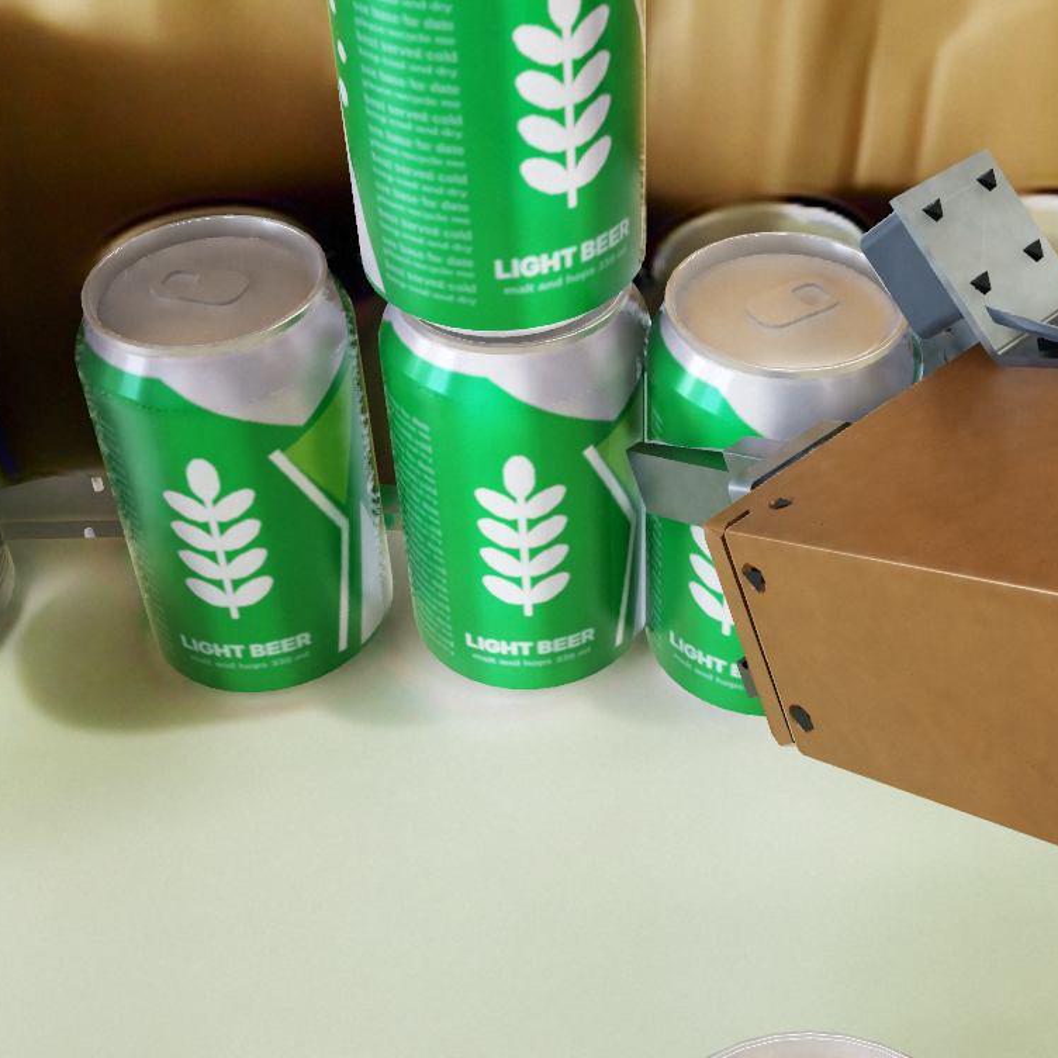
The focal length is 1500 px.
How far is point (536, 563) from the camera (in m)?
0.35
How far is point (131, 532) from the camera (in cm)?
35.6
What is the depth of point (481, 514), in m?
0.34
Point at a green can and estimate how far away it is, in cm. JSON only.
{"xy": [252, 320], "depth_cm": 33.1}
